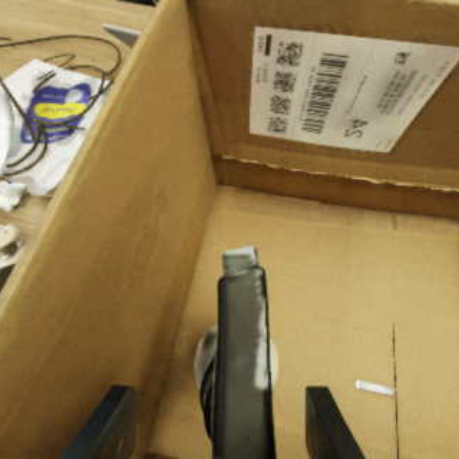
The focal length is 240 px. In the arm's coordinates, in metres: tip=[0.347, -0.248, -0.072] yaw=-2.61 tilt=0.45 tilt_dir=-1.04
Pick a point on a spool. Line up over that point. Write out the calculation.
Spool: at (7, 251)
Where the gripper would land: (223, 397)
Error right in the image ≈ -0.312 m
Error up in the image ≈ 0.128 m
Image right, in the arm's axes = (cos(yaw), sin(yaw)) = (cos(-2.61), sin(-2.61)) = (-0.862, -0.507)
Image up, in the arm's axes = (-sin(yaw), cos(yaw)) = (0.507, -0.862)
Move = error right * image right + error up * image up = -0.312 * (-0.862, -0.507) + 0.128 * (0.507, -0.862) = (0.334, 0.048) m
Goal = tip + move = (0.347, -0.248) + (0.334, 0.048) = (0.681, -0.200) m
Length of the move = sqrt(0.334^2 + 0.048^2) = 0.337 m
Lined up before moving (within 0.02 m)? 0.337 >= 0.02, so no
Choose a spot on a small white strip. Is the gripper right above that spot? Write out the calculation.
Small white strip: at (386, 389)
Where the gripper would land: (223, 397)
Error right in the image ≈ 0.181 m
Error up in the image ≈ -0.038 m (as if seen from straight overhead; perspective puts the point's pixel above the landing spot)
Image right, in the arm's axes = (cos(yaw), sin(yaw)) = (cos(-2.61), sin(-2.61)) = (-0.862, -0.507)
Image up, in the arm's axes = (-sin(yaw), cos(yaw)) = (0.507, -0.862)
Move = error right * image right + error up * image up = 0.181 * (-0.862, -0.507) + (-0.038) * (0.507, -0.862) = (-0.175, -0.059) m
Goal = tip + move = (0.347, -0.248) + (-0.175, -0.059) = (0.172, -0.307) m
Length of the move = sqrt((-0.175)^2 + (-0.059)^2) = 0.185 m
Lined up (within 0.02 m)? 0.185 >= 0.02, so no
